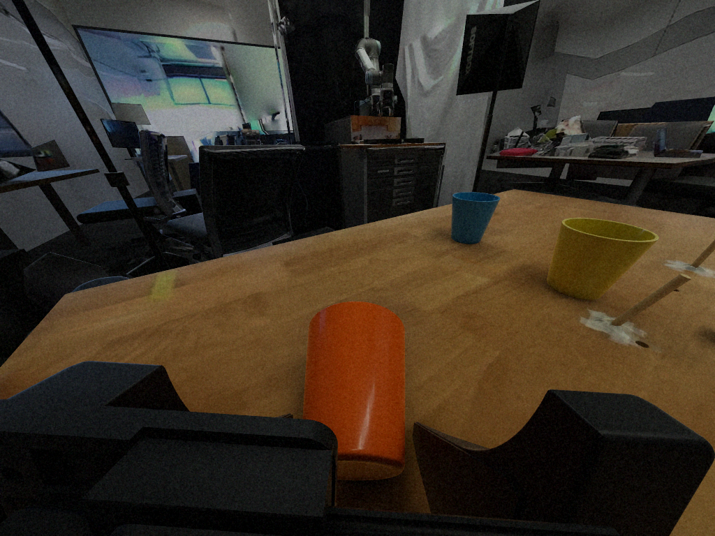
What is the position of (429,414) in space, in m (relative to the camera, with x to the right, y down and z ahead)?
(0.052, 0.107, 0.162)

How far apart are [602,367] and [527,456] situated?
0.227m

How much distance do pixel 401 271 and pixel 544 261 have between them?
235 mm

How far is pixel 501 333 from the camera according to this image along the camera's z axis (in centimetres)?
22.6

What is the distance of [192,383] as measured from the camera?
0.186 meters

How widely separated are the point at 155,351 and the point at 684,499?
31.4cm

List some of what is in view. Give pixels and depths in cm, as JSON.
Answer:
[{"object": "yellow cup", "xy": [600, 248], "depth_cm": 23.2}, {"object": "blue cup", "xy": [470, 204], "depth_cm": 37.4}, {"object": "wooden stick", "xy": [694, 269], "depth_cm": 31.8}, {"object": "orange cup", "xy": [352, 351], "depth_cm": 13.0}]

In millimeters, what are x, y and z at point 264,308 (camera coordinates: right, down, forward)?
(-113, 50, 268)

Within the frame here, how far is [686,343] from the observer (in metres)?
0.211

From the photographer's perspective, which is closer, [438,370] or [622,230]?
[438,370]

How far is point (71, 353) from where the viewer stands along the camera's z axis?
21.5 centimetres

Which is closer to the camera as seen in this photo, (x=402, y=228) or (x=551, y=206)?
(x=402, y=228)

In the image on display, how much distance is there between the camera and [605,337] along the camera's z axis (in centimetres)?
21.9

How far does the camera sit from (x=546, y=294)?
281 mm

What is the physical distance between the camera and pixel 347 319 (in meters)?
0.145

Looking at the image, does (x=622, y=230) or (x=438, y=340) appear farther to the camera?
(x=622, y=230)

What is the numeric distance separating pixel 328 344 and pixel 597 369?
0.234 meters

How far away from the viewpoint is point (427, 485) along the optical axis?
10.7 centimetres
